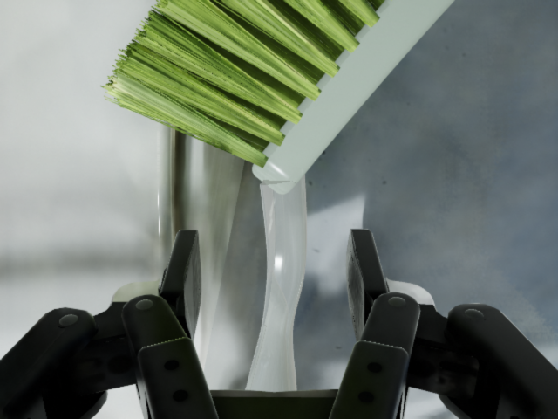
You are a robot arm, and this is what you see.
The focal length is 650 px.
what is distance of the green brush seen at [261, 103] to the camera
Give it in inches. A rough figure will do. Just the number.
7
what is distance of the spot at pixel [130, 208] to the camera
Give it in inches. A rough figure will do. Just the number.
9
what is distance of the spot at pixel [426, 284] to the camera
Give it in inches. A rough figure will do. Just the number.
9
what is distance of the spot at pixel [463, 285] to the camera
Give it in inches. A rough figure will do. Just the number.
9
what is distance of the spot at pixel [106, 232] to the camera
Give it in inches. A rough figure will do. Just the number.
10
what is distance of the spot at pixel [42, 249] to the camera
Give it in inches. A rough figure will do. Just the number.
10
